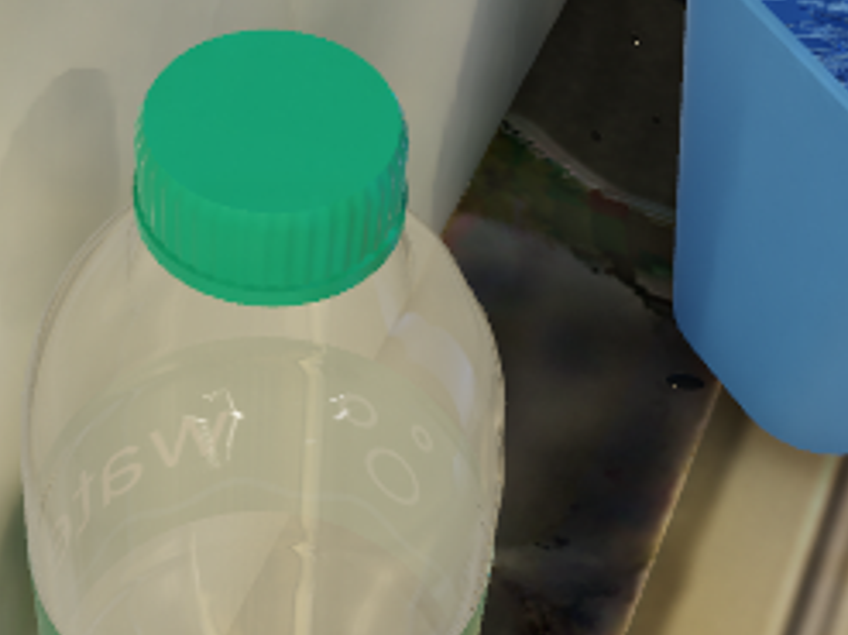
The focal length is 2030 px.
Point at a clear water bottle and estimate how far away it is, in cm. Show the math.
Location: (221, 629)
Edge pixels: (35, 588), (487, 588)
Size in pixels = 487 - 35 = 452 px
Actual size ≈ 5.4 cm
Distance = focal length * actual size / size in pixels = 2030 * 5.4 / 452 = 24.3 cm
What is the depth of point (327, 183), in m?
0.197
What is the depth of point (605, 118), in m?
0.499
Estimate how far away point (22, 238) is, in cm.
23.2
